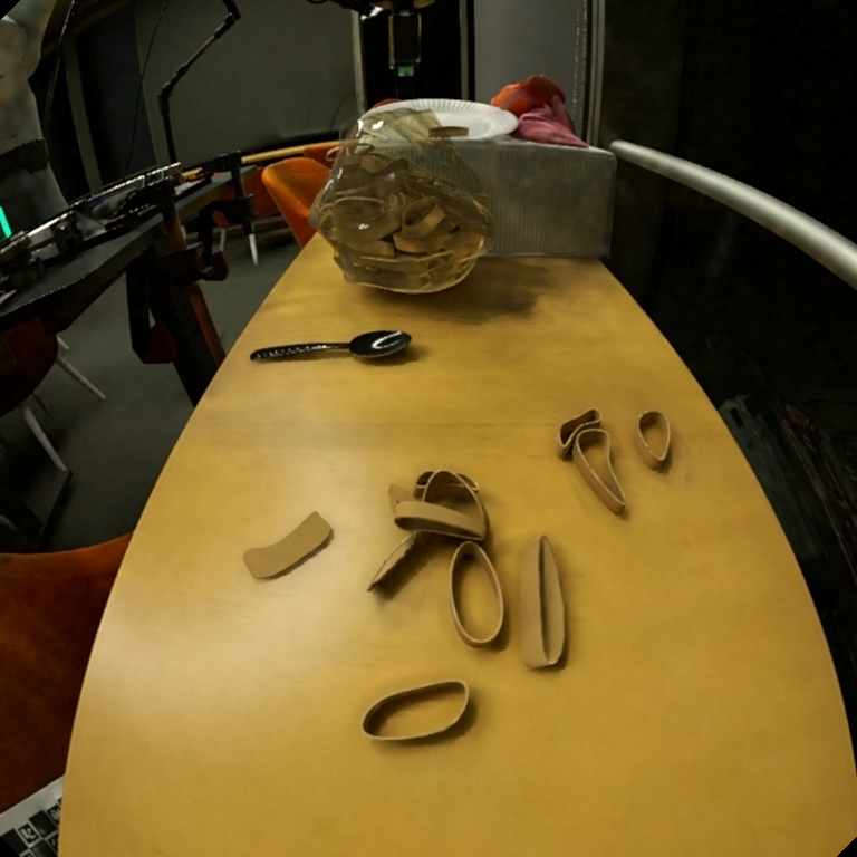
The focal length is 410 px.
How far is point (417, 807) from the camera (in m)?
0.123
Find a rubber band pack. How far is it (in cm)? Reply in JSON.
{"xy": [426, 217], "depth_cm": 33.1}
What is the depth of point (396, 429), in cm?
29.0
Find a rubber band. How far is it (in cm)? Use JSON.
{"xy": [253, 560], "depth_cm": 21.2}
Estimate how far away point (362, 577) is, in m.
0.209
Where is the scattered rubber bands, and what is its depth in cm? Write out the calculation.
Location: (425, 512)
Opposite edges: (395, 514), (484, 524)
Apparent size = sqrt((484 - 395)**2 + (524 - 514)**2) = 90 px
Physical size ~ 4.8 cm
Depth = focal length * physical size / apparent size = 410 * 4.8 / 90 = 21.9 cm
